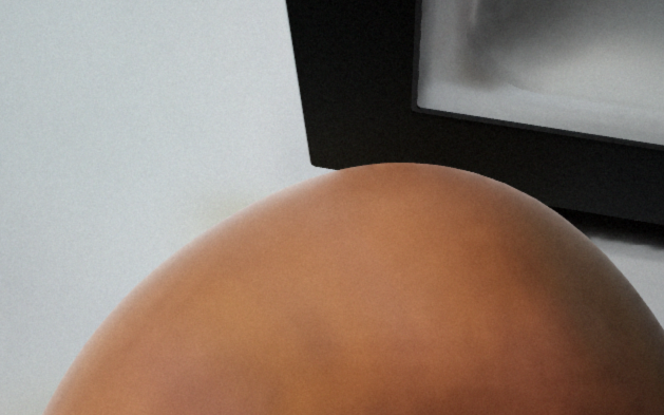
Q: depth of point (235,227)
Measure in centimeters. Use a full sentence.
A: Seen from the camera, point (235,227) lies at a depth of 7.7 cm.
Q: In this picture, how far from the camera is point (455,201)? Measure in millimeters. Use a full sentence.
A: Point (455,201) has a depth from the camera of 74 mm.
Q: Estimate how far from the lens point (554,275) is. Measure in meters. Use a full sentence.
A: The z-distance from the camera to point (554,275) is 0.068 m.
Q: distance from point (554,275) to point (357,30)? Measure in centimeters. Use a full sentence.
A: The segment joining point (554,275) and point (357,30) has a length of 8.4 cm.
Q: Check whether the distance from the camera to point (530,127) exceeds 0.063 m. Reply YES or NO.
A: YES.
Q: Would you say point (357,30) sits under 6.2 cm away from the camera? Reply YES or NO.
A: NO.
